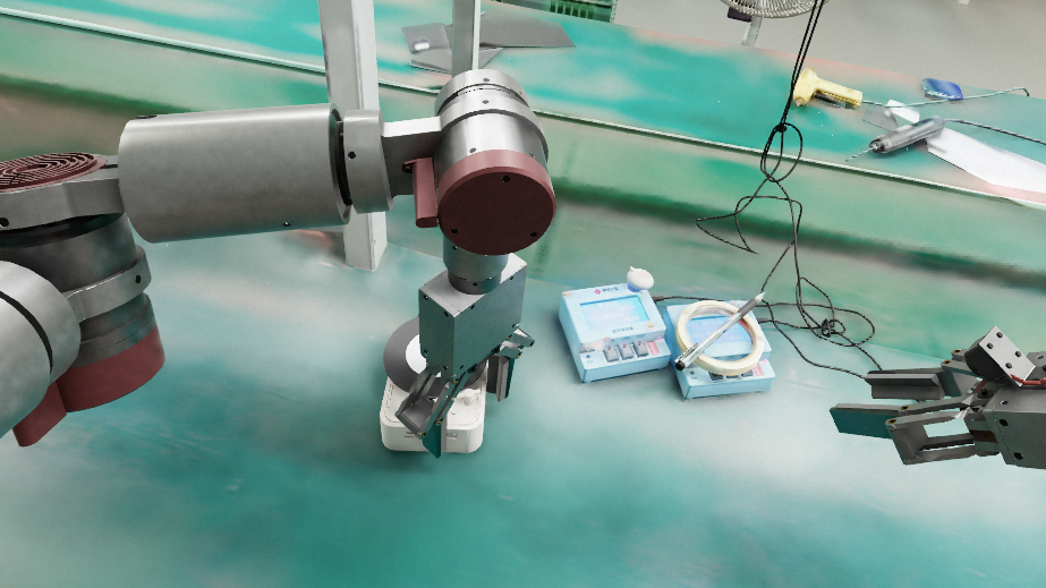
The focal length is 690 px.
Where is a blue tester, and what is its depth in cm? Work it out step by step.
Location: (627, 334)
Opposite edges: (566, 338), (662, 321)
Span in pixels = √((662 − 566)² + (338 − 321)²) = 97 px
Actual span ≈ 10.9 cm
Depth = focal length × actual span ÷ span in pixels = 690 × 10.9 ÷ 97 = 77.5 cm
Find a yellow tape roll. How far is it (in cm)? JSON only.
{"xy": [749, 329], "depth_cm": 77.1}
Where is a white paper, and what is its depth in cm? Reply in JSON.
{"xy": [989, 156], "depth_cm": 123.8}
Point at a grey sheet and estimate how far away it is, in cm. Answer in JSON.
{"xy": [506, 34], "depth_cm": 139.3}
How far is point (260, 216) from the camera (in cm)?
38.2
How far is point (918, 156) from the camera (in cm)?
121.6
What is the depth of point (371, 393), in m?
0.718
